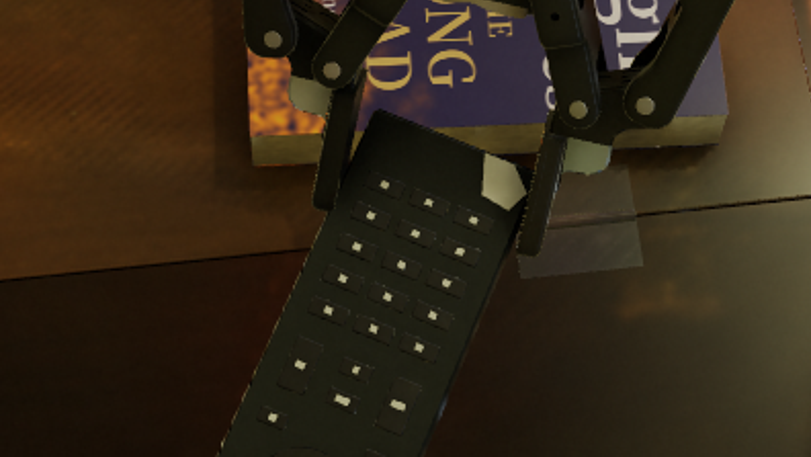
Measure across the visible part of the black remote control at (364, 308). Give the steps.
Physical span ~ 5.1 cm
Edge pixels: (296, 279), (466, 352)
Span in pixels = sqrt((466 - 296)**2 + (352 - 279)**2) = 185 px
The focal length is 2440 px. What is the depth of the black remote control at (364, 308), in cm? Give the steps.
Depth = focal length * physical span / span in pixels = 2440 * 5.1 / 185 = 67.3 cm
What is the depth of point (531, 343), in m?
0.964
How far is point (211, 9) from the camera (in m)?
1.024
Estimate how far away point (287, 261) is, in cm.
97.2
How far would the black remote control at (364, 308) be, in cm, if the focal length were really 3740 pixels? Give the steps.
Depth = focal length * physical span / span in pixels = 3740 * 5.1 / 185 = 103.1 cm
